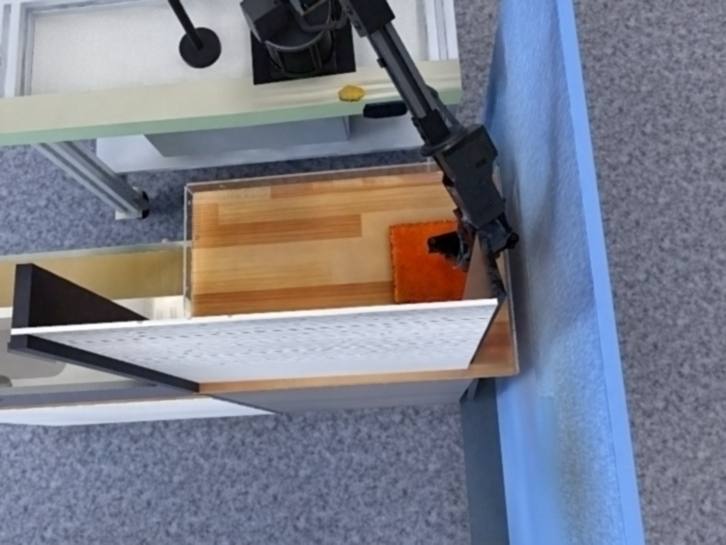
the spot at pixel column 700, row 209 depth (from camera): 1.411 metres
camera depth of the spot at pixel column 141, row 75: 1.032 metres
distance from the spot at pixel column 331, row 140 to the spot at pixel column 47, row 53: 0.481 metres
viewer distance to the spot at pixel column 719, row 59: 1.483 metres
